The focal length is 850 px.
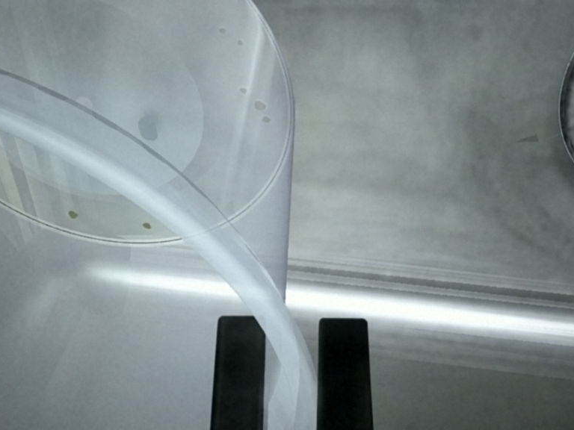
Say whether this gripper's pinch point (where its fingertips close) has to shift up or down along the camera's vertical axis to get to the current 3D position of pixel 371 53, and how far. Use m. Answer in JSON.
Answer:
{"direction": "up", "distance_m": 0.076}

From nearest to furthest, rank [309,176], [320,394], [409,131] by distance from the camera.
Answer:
[320,394] → [409,131] → [309,176]

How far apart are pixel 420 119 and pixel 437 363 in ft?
0.347

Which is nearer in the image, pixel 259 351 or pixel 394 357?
pixel 259 351

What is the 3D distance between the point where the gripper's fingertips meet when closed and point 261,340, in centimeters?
1.3

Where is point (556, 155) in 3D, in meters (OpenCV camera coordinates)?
(0.098, -0.022, 0.309)

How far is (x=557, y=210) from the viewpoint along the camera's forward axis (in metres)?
0.321

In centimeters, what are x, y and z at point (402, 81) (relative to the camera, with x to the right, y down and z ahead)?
(3.9, -4.5, 28.9)

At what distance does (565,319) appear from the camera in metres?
0.347

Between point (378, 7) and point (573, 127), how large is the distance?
3.34 inches

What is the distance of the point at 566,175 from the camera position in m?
0.314

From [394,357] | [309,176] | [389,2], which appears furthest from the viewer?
[394,357]

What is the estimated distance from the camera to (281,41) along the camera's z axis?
0.935 feet

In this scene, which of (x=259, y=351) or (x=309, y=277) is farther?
(x=309, y=277)

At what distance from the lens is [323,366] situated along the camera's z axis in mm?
119

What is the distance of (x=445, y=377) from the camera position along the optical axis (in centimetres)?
34.1

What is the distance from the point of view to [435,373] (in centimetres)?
34.3

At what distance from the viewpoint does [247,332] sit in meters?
0.122

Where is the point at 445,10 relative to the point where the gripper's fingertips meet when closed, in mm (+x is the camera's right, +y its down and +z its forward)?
(48, -86, 136)

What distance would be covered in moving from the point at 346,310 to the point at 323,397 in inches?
9.63

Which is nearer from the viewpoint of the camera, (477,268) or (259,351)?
(259,351)

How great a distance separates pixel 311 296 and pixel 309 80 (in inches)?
4.12

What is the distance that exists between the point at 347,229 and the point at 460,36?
0.096 meters

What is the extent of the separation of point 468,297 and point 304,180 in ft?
0.285

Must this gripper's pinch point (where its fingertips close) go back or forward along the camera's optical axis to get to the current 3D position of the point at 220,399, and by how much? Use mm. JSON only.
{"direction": "back", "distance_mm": 18}

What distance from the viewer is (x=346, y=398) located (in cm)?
11.5

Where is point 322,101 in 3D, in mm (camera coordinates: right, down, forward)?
(13, -40, 300)
